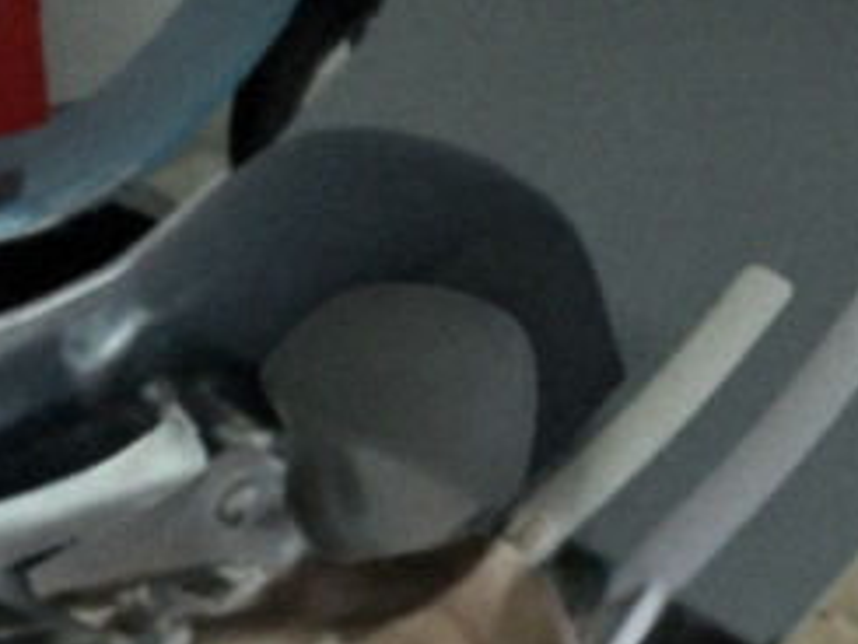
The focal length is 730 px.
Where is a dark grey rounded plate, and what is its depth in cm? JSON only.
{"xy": [450, 418], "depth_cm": 16.4}
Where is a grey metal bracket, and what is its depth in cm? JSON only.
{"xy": [201, 554], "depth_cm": 19.2}
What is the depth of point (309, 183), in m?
0.191
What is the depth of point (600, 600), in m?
0.177
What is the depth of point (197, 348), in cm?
21.4
